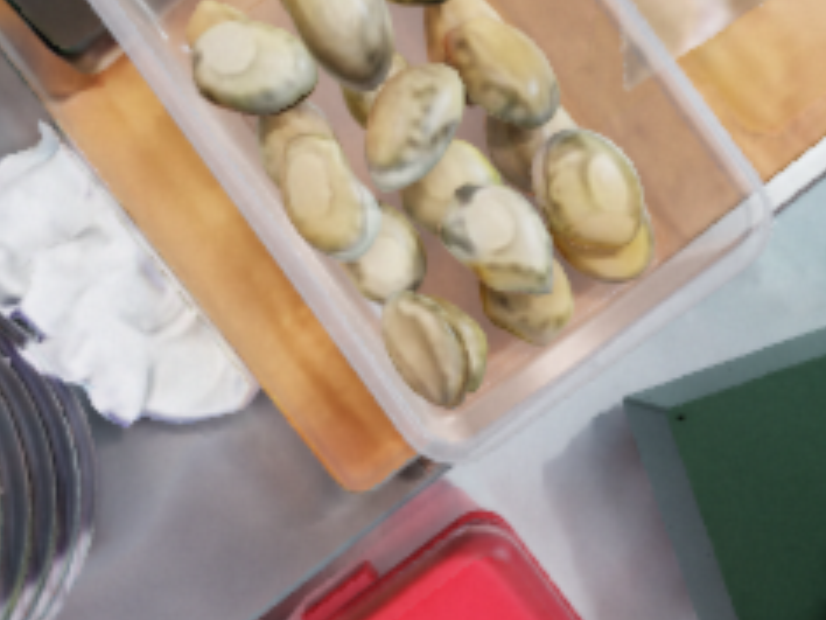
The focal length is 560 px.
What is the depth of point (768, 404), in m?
0.90
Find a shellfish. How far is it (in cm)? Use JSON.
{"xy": [414, 141], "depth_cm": 23.5}
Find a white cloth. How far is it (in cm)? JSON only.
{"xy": [40, 218], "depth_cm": 30.0}
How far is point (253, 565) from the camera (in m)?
0.32
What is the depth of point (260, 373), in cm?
28.2
